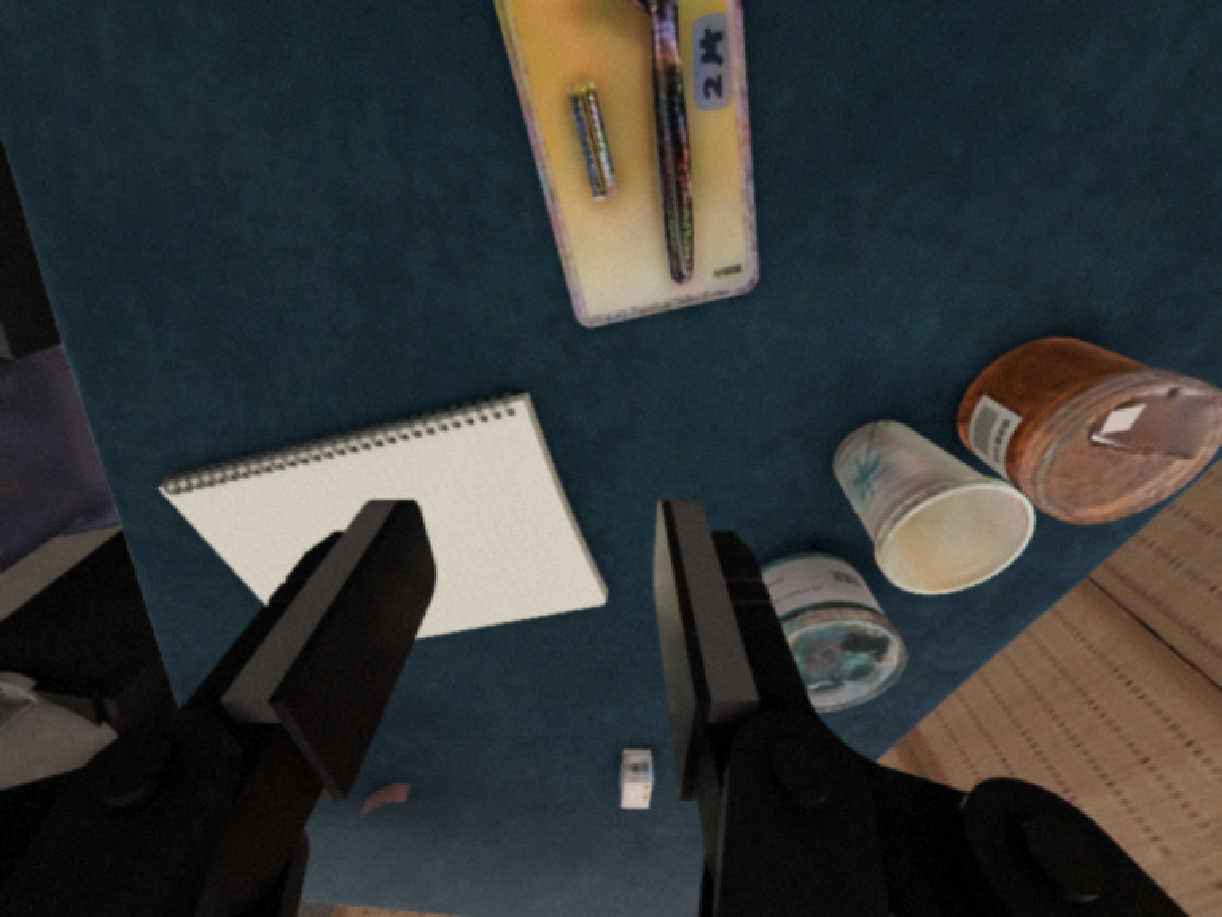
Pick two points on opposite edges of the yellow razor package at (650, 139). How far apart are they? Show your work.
Real size ≈ 9.8 cm
Edge pixels: (536, 165), (749, 118)
Size in pixels = √((749 - 536)² + (165 - 118)²) = 218 px
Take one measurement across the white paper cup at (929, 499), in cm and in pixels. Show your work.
Real size ≈ 7.3 cm
Edge pixels: (886, 577), (954, 457)
Size in pixels = √((954 - 886)² + (577 - 457)²) = 138 px
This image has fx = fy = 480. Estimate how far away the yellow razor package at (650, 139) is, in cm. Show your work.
Distance = focal length · real size / size in pixels = 480 · 9.8 / 218 = 21.6 cm
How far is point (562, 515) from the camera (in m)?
0.326
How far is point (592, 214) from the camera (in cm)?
23.4
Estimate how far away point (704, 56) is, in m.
0.203
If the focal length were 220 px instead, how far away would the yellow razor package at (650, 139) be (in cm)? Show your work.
Distance = focal length · real size / size in pixels = 220 · 9.8 / 218 = 9.9 cm
